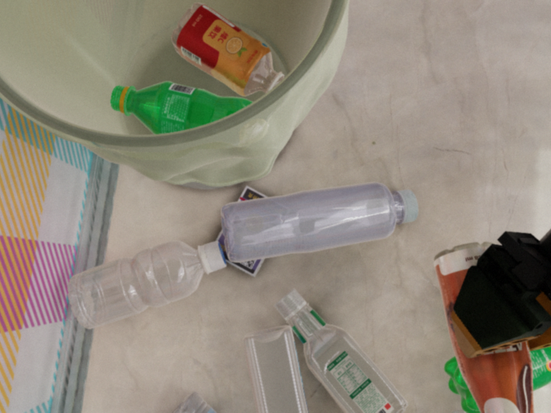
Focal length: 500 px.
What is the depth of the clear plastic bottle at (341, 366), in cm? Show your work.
Actual span ≈ 5.4 cm
Edge pixels: (321, 383), (362, 349)
Apparent span = sqrt((362 - 321)^2 + (383 - 349)^2) = 53 px
Distance from the camera = focal length * actual span / apparent span = 500 * 5.4 / 53 = 50.9 cm
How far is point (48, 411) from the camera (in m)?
0.572
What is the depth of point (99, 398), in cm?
56.1
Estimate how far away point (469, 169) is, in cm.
60.2
